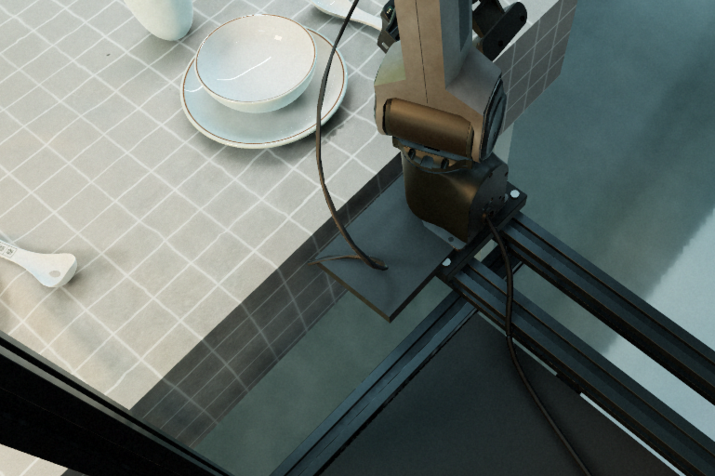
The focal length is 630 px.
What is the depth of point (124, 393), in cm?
55.6
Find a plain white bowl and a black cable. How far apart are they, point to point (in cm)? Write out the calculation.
Plain white bowl: at (276, 51), depth ~ 70.0 cm
Black cable: at (557, 431), depth ~ 56.8 cm
Difference across the image ~ 48.3 cm
Depth difference = 70.0 - 56.8 = 13.2 cm
Total distance = sqrt(difference across the image**2 + depth difference**2) = sqrt(48.3**2 + 13.2**2) = 50.1 cm
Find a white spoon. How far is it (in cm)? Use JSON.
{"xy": [20, 256], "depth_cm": 61.0}
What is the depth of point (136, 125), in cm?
68.7
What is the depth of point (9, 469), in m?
0.530
